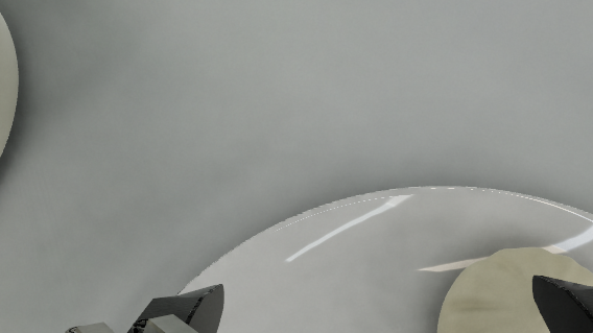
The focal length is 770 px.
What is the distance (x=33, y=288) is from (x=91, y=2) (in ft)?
0.619

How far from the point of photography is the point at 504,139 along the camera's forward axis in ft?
1.341

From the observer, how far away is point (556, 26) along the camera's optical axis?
447 mm

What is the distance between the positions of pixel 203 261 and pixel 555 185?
0.183 m

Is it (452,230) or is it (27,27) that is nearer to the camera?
(452,230)

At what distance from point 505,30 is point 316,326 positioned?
0.213m

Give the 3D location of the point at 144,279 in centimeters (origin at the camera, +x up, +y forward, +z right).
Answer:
(-5.5, 37.9, -7.4)

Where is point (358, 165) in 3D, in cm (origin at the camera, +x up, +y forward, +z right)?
(0.1, 40.6, 3.3)

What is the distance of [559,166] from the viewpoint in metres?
0.398

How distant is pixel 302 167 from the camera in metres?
0.407

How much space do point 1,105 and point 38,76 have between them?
46 millimetres

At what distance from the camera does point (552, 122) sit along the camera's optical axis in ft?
1.353

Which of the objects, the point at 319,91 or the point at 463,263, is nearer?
the point at 463,263

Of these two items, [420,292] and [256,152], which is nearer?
[420,292]

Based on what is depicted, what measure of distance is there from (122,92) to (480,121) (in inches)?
7.92

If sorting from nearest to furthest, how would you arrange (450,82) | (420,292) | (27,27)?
(420,292) < (450,82) < (27,27)

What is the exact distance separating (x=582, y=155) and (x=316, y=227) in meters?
0.151

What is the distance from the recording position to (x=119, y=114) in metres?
0.433

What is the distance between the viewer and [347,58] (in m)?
0.444

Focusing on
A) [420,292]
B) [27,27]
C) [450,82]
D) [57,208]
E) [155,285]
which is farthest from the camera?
[27,27]

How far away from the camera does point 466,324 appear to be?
31.0 centimetres

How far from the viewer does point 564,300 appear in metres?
0.186

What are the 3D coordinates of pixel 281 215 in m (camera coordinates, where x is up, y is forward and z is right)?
(-0.025, 0.393, -0.008)
